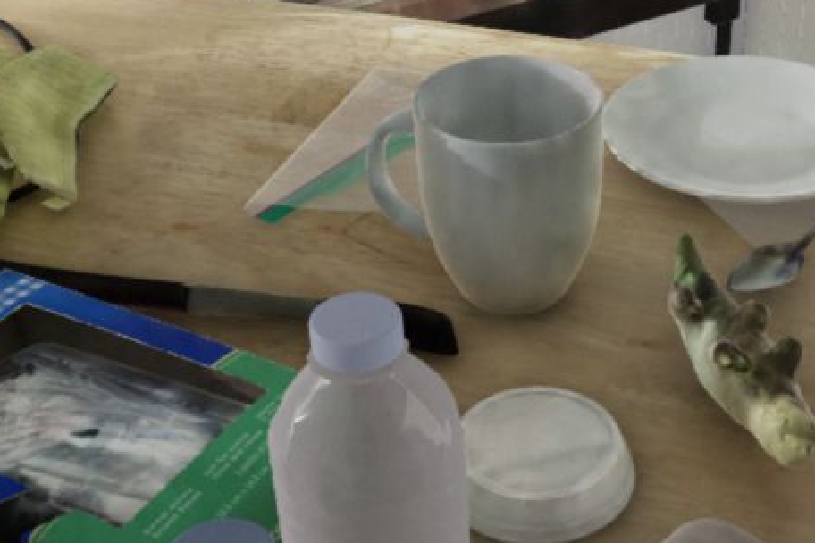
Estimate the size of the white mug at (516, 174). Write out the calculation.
Physical span ≈ 11.8 cm
Endpoints: (425, 80), (588, 249)
Span in the image = √((588 − 425)² + (249 − 80)²) = 235 px
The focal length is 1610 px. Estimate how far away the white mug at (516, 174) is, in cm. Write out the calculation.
Distance from the camera = focal length × physical span ÷ span in the image = 1610 × 11.8 ÷ 235 = 80.8 cm
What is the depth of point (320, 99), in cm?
102.2
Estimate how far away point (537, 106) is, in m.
0.839
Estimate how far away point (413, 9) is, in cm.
131.3
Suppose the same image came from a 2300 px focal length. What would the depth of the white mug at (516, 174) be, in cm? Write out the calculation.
Distance from the camera = focal length × physical span ÷ span in the image = 2300 × 11.8 ÷ 235 = 115.5 cm
